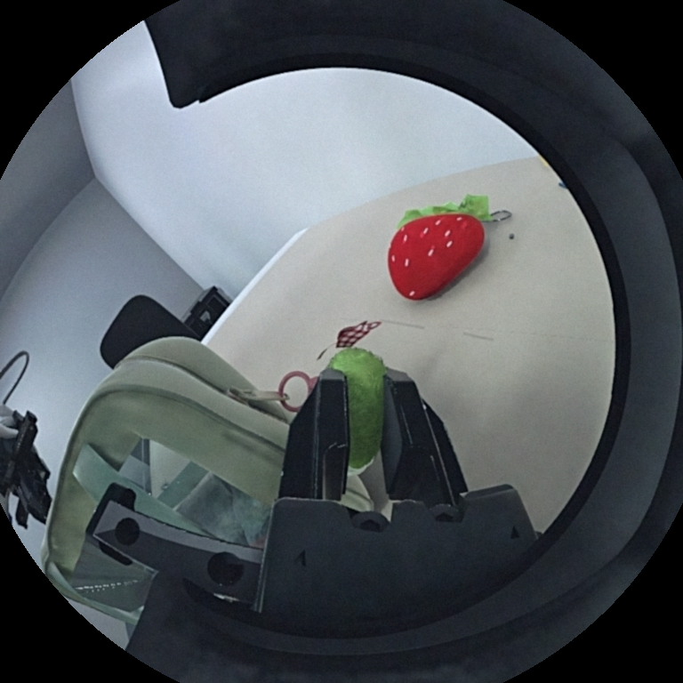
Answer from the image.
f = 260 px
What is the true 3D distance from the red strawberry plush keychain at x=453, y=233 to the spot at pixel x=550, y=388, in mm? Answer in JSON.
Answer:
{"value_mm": 140}
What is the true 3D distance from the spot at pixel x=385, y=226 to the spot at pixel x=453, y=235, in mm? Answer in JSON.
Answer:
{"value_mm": 236}
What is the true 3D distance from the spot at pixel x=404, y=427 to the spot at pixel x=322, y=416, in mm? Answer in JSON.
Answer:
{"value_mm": 21}
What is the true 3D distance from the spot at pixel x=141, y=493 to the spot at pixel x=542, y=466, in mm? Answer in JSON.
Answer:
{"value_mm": 173}
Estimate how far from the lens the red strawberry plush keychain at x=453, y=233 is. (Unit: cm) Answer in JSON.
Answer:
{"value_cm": 18.8}
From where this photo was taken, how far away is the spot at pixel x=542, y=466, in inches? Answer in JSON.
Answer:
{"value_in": 3.6}
